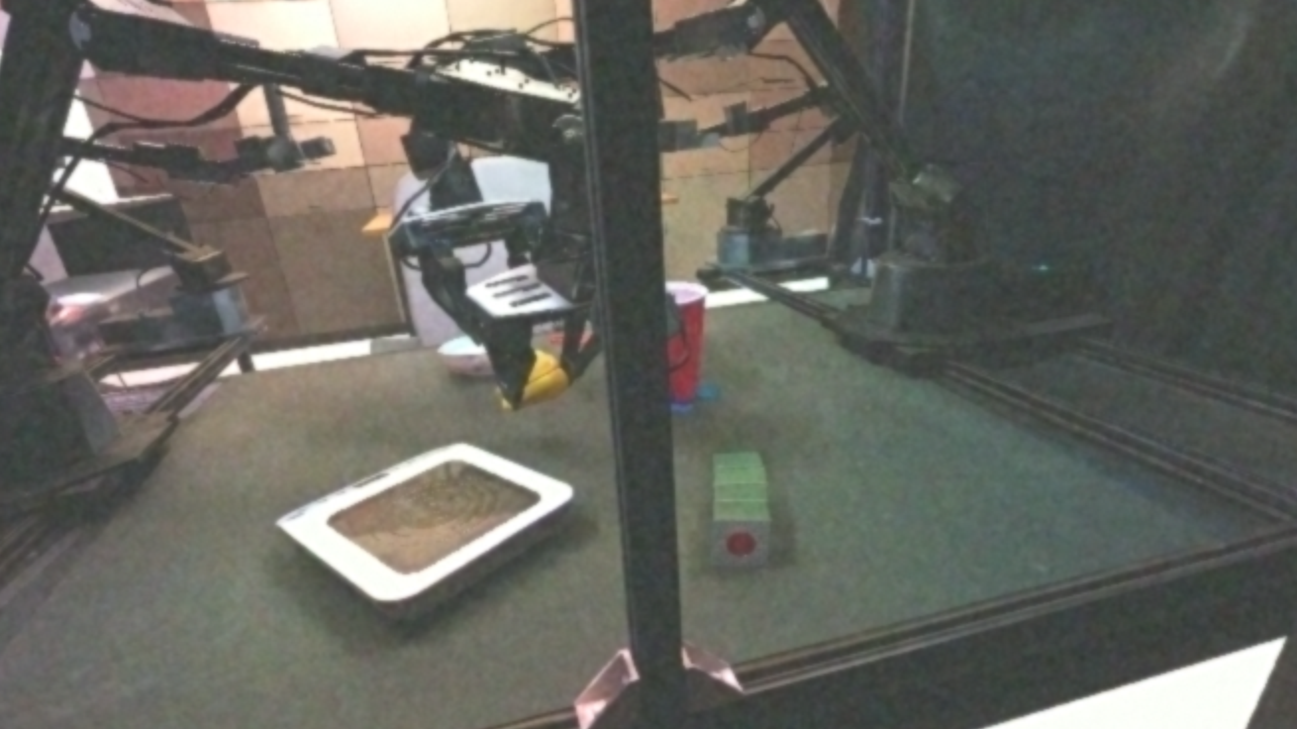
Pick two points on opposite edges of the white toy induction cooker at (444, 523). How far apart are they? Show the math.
True size ≈ 15.7 cm
Opposite edges: (333, 574), (548, 476)
Size in the image = √((548 − 333)² + (574 − 476)²) = 236 px
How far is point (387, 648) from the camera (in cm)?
37.3
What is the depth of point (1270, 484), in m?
0.426
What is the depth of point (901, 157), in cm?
66.7
